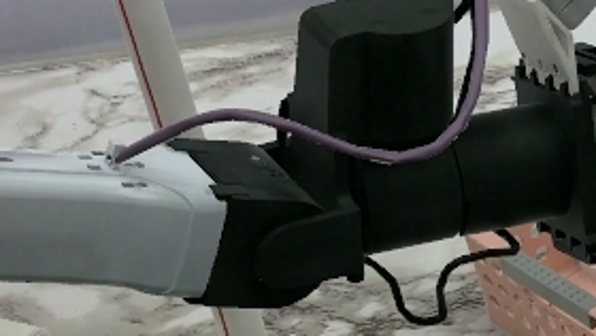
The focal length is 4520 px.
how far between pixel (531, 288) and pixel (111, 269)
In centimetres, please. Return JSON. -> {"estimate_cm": 44}
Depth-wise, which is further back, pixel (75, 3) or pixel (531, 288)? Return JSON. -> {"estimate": "pixel (75, 3)"}
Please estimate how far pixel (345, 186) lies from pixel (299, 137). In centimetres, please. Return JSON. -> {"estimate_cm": 4}
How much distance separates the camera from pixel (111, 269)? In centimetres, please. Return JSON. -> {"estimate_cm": 208}
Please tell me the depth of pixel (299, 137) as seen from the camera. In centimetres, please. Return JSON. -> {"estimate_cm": 214}
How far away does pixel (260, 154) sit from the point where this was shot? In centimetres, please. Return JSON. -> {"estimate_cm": 214}
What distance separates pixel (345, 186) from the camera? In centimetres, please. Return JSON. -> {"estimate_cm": 212}
